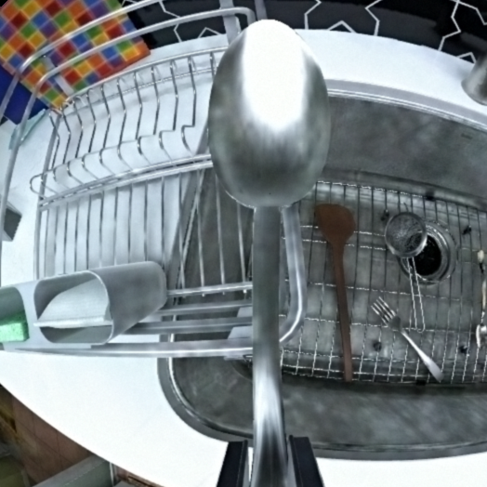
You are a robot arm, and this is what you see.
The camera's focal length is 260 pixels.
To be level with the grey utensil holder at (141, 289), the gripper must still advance 103 millimetres.
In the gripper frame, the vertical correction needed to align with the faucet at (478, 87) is 327 millimetres up.
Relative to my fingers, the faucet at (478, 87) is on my right.
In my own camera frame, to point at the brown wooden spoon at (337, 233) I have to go up.
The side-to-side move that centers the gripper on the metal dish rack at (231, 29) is 46 millimetres to the left.
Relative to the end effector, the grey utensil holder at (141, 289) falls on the left.
